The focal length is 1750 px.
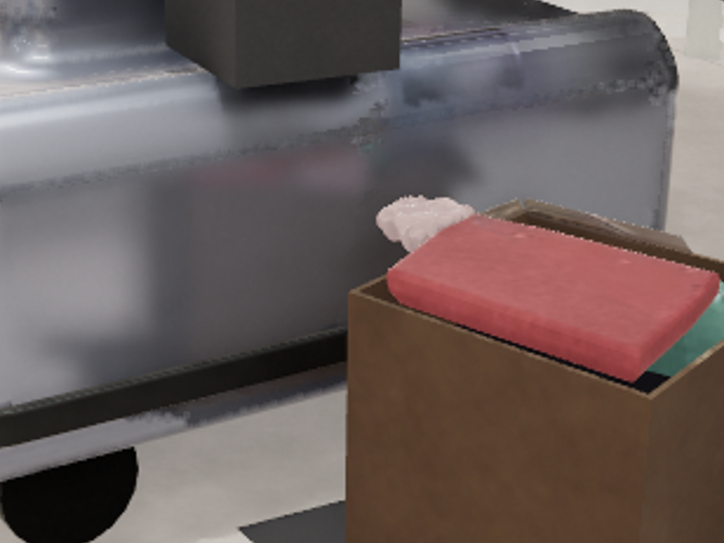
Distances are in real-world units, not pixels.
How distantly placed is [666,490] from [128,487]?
0.494 m

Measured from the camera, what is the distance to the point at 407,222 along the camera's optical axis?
4.418 feet

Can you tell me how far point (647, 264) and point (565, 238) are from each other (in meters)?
0.076

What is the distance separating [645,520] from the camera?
1.157 meters

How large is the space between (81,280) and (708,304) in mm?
462

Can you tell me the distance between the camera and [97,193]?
129.1cm

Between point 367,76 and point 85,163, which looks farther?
point 367,76

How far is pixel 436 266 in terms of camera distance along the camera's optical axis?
4.176 ft

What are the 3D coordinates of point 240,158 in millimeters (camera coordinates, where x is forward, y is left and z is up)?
(1350, 93, 87)

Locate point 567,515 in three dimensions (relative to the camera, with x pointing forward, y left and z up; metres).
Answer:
(1.194, -0.141, -0.167)

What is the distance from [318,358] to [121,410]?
17.7 centimetres

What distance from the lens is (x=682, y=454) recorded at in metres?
1.184

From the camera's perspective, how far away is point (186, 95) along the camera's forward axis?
133.5 cm

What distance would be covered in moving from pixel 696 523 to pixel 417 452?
0.207 metres

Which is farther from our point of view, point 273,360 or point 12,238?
point 273,360

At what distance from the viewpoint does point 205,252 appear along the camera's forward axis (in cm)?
135.9

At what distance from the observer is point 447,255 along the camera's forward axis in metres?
1.295

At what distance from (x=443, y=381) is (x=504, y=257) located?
114mm

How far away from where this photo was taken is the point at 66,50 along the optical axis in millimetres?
1427

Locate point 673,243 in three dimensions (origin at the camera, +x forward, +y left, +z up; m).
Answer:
(1.377, -0.247, 0.022)

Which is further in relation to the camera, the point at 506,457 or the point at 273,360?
the point at 273,360
